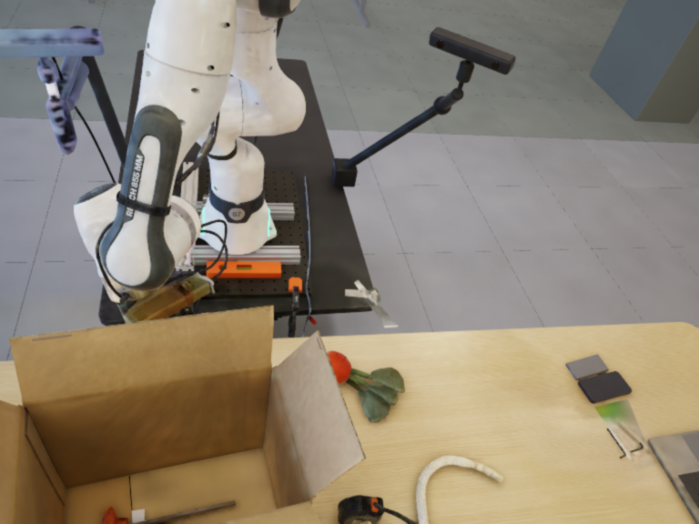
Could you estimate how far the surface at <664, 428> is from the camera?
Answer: roughly 115.3 centimetres
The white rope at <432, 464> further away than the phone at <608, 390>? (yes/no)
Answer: no
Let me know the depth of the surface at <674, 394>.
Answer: roughly 122.2 centimetres
